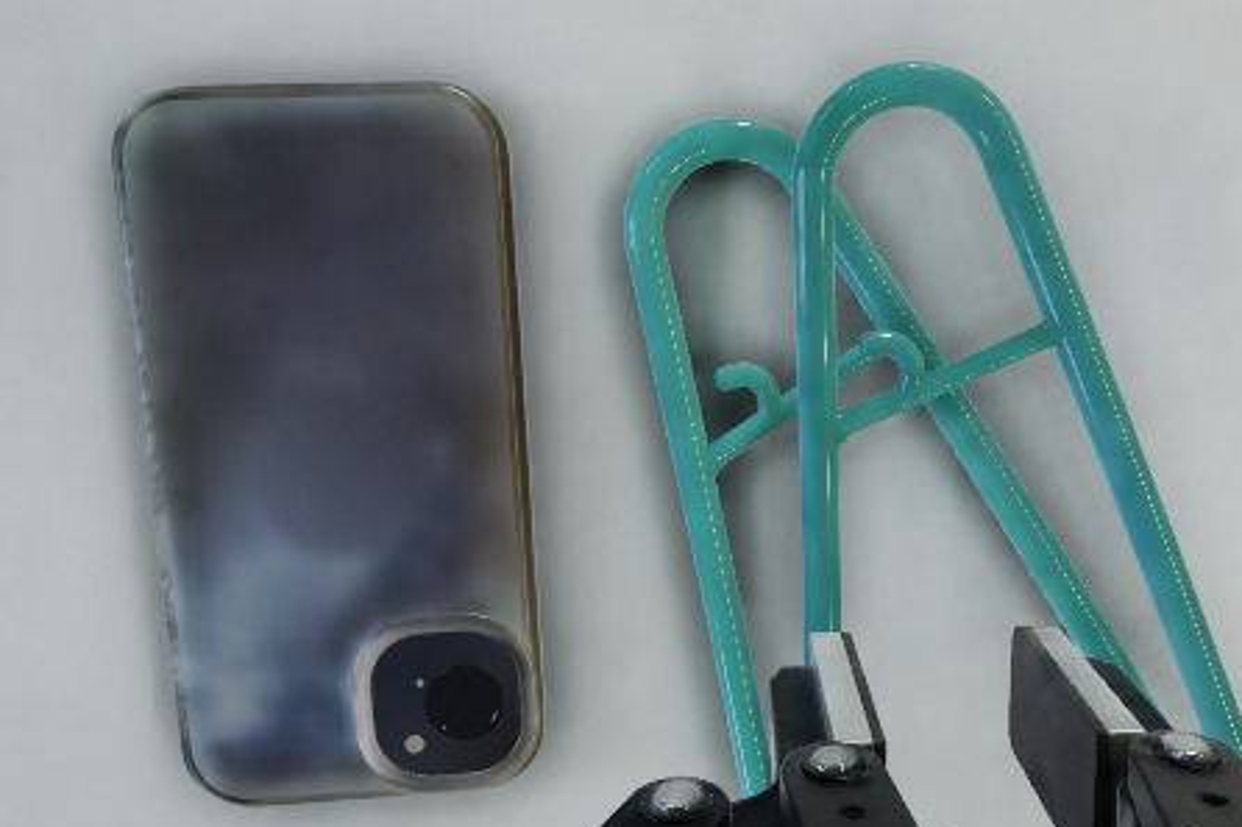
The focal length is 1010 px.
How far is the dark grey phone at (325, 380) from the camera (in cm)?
21.4
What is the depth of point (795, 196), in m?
0.199
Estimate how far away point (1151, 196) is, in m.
0.232
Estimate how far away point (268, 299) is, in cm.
20.7
